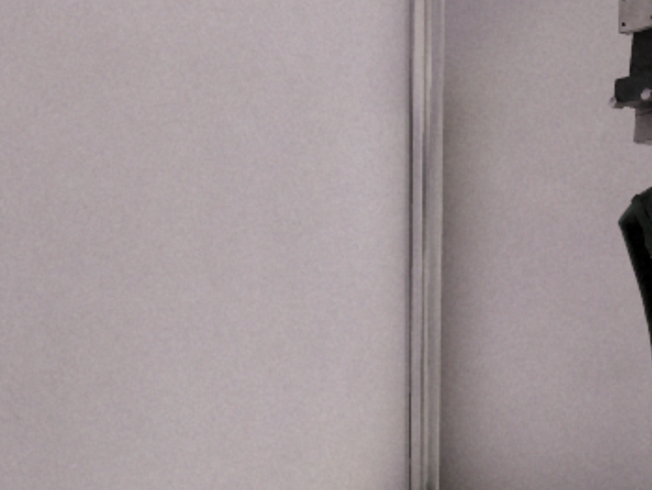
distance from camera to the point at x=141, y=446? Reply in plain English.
The depth is 50.6 cm.
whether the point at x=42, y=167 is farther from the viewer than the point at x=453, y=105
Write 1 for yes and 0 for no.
0
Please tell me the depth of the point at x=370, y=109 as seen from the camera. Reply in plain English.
Roughly 80.5 cm from the viewpoint.
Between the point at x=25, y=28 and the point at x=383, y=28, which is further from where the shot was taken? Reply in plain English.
The point at x=383, y=28.
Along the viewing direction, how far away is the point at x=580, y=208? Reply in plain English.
Around 81.4 cm.
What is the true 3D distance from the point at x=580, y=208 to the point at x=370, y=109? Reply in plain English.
Somewhere around 22.4 cm.
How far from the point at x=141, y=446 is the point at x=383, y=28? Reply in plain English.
Close to 49.1 cm.
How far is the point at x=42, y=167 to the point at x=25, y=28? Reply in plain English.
Best guess: 6.6 cm.
